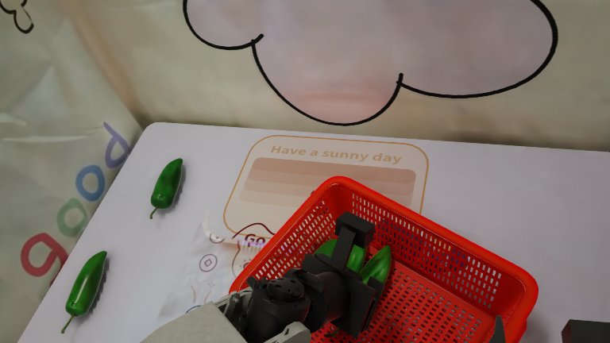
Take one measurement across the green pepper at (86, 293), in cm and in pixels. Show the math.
Real size ≈ 4.1 cm
Edges: (72, 287), (95, 297)
Size in pixels = √((95 - 72)² + (297 - 287)²) = 25 px
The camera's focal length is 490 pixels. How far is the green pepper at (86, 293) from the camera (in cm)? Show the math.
Distance = focal length × real size / size in pixels = 490 × 4.1 / 25 = 80.4 cm
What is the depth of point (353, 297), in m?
0.597
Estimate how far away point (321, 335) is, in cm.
72.7
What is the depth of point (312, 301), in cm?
55.5
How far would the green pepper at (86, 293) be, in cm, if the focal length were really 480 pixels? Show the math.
Distance = focal length × real size / size in pixels = 480 × 4.1 / 25 = 78.7 cm
